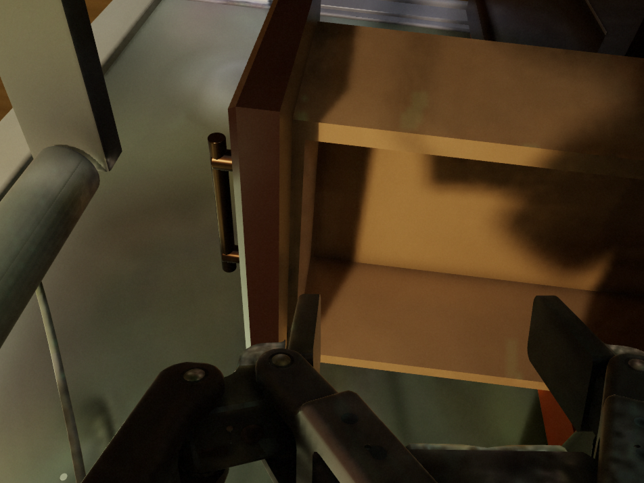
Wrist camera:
Question: The point at (72,79) and the point at (427,38): which one is nearer to the camera?
Options: the point at (72,79) | the point at (427,38)
Answer: the point at (72,79)

Question: What's the camera's distance to the point at (465,69)?
Options: 27.6 centimetres | 14.1 centimetres
Answer: 27.6 centimetres

Question: How much distance separates the camera from the point at (334,60)?
Options: 17.6 centimetres | 27.3 centimetres
Answer: 27.3 centimetres

Question: Give me the difference in range between the point at (201,111) and the point at (578,14), the first being farther.
Options: 29.4 centimetres | 93.2 centimetres | 52.4 centimetres | 166.0 centimetres
Answer: 29.4 centimetres

